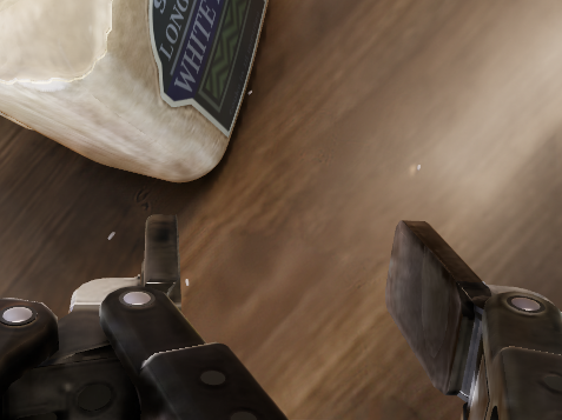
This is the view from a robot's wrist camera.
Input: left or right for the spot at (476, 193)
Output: right
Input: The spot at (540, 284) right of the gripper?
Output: yes
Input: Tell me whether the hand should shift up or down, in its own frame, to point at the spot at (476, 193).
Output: down
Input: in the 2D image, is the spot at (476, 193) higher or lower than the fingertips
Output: higher
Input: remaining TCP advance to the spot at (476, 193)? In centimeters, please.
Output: about 9.3 centimetres
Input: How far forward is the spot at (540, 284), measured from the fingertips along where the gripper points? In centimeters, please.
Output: about 6.9 centimetres
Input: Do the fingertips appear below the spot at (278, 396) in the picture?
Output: no
